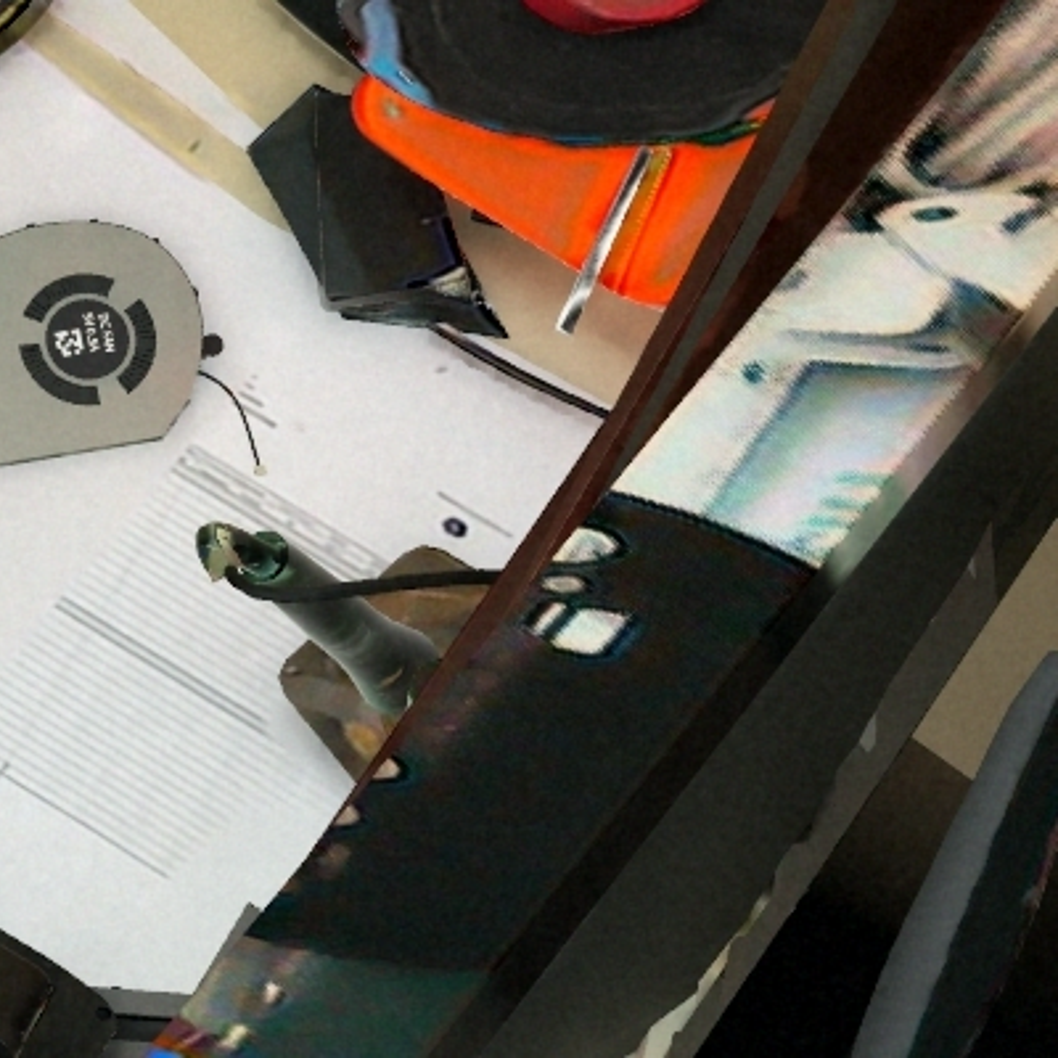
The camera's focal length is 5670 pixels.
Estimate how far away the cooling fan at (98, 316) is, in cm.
194.8
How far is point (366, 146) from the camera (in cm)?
188.9
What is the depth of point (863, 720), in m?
1.882
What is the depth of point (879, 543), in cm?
182.3
